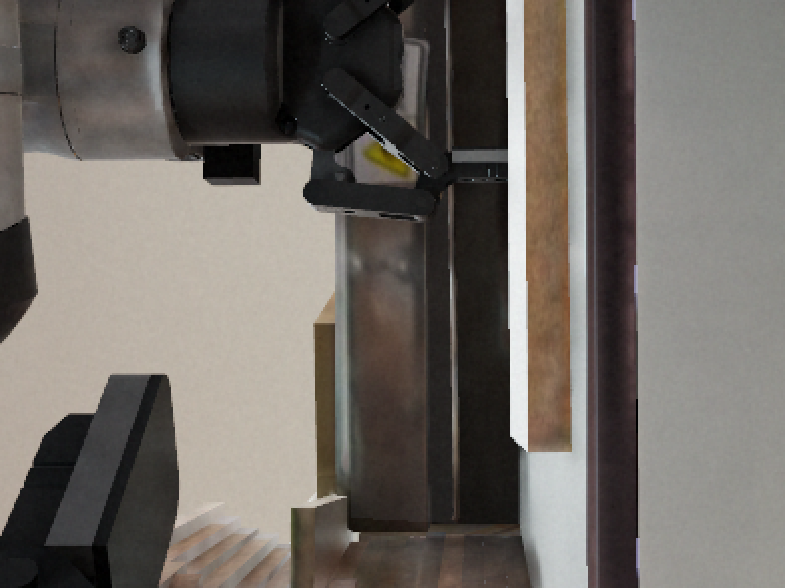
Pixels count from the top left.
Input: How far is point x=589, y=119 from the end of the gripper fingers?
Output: ~0.172 metres
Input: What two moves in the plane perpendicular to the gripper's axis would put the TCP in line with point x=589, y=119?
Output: right 0.029 metres, then down 0.026 metres
